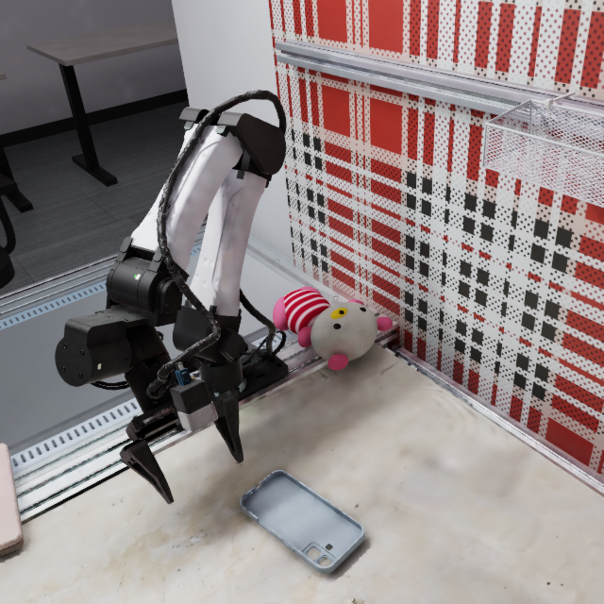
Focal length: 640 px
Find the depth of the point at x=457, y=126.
0.821 metres
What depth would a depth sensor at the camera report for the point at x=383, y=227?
1.023 metres
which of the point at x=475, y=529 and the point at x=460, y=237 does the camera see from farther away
The point at x=460, y=237
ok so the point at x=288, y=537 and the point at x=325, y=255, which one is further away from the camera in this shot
The point at x=325, y=255
